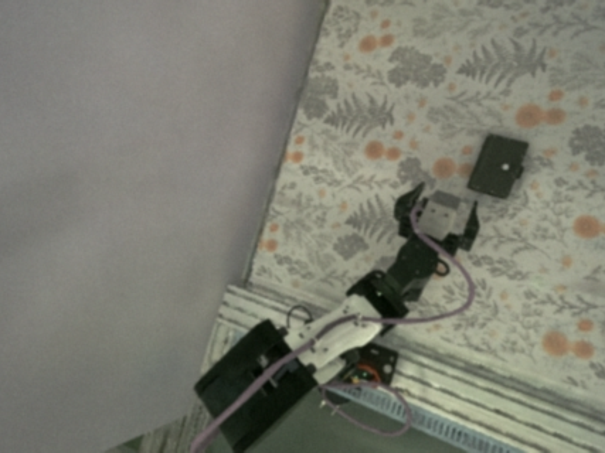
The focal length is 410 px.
Depth reading at the card holder near <496, 157>? Round it. 73cm
is the camera less than 200cm away from the spot at pixel <517, 61> yes
Tell me how far into the scene the spot at pixel <502, 293> sits, measured from the camera. Round it. 71cm
From where this photo was taken, how far away is the spot at pixel <595, 40>? Round it. 70cm
which one is more distant the spot at pixel <584, 265> or the spot at pixel <447, 88> the spot at pixel <447, 88>
hey which is further back, the spot at pixel <445, 436> or the spot at pixel <420, 36> the spot at pixel <420, 36>
